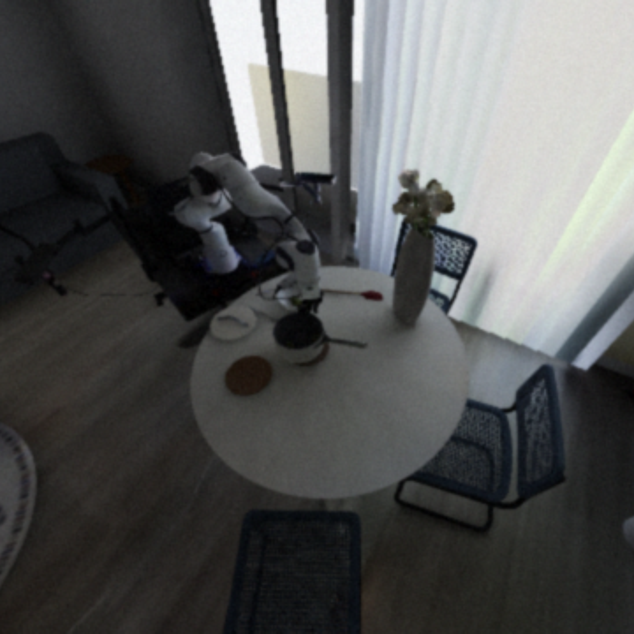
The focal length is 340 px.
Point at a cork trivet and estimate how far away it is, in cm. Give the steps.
Position in the image: (249, 377)
Endpoints: (225, 375), (271, 375)
Size in the image = 271 - 225 = 46 px
Real size ≈ 17.8 cm
Distance from the camera = focal length × real size / size in the image = 340 × 17.8 / 46 = 131.6 cm
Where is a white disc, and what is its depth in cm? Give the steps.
Position in the image: (221, 328)
Endpoints: (211, 323), (254, 323)
Size in the image = 254 - 211 = 43 px
Real size ≈ 19.3 cm
Distance from the camera = focal length × real size / size in the image = 340 × 19.3 / 43 = 152.6 cm
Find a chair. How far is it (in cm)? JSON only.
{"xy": [501, 493], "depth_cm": 134.1}
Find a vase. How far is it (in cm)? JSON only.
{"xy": [418, 259], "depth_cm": 126.2}
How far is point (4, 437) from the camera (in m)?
1.89
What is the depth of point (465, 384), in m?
1.32
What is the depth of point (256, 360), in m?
1.38
